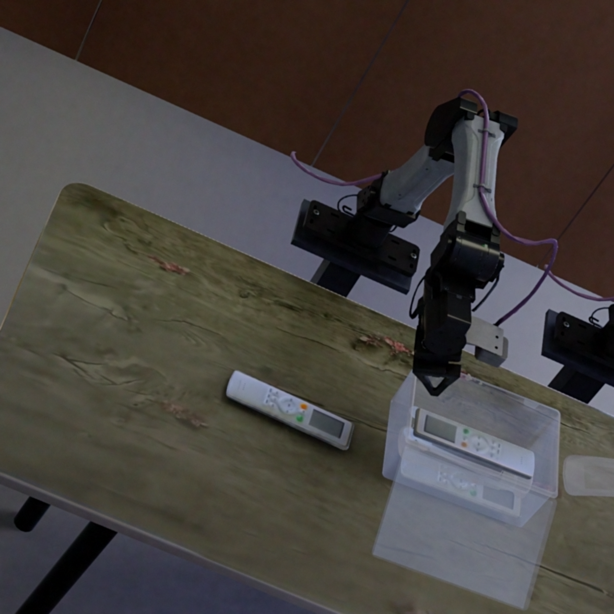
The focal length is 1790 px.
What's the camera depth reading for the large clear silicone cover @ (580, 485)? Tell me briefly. 8.6 feet, roughly.
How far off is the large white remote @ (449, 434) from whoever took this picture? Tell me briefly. The depth is 8.8 feet.
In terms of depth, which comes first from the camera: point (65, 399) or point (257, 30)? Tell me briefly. Point (65, 399) is closer to the camera.
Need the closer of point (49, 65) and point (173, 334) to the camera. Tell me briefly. Point (173, 334) is nearer the lens.
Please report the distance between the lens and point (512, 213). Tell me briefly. It's 13.8 feet away.
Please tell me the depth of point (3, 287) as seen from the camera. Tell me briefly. 11.8 feet from the camera.
